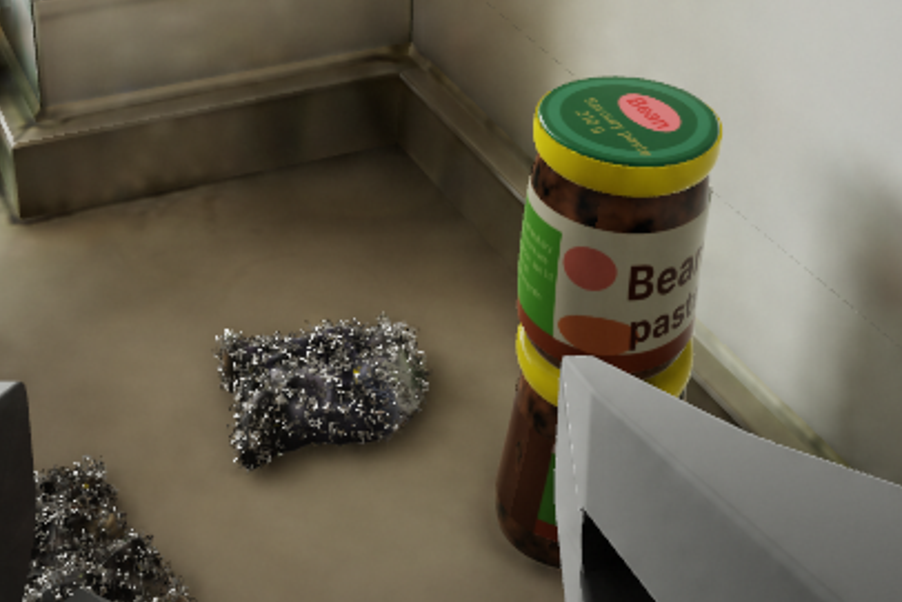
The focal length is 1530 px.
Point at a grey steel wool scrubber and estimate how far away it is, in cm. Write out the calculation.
Location: (305, 385)
Edges: (240, 401), (426, 369)
Size in pixels = √((426 - 240)² + (401 - 369)²) = 189 px
Real size ≈ 8.5 cm
Distance = focal length × real size / size in pixels = 1530 × 8.5 / 189 = 68.8 cm
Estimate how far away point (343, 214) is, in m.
0.81
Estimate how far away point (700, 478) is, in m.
0.08
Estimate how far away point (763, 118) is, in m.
0.57
